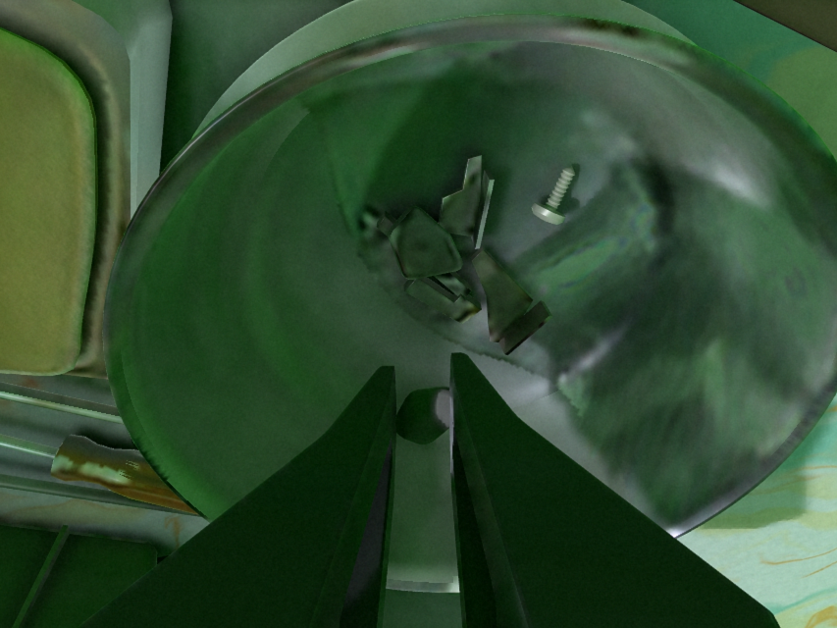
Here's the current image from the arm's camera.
the small angular bracket @ (x=504, y=293) L/R of the gripper = right
the flat pentagonal chip depth along approach from the fingertips = 28 millimeters
remaining stroke from the jaw tips to the small angular bracket @ (x=504, y=293) = 33 millimeters
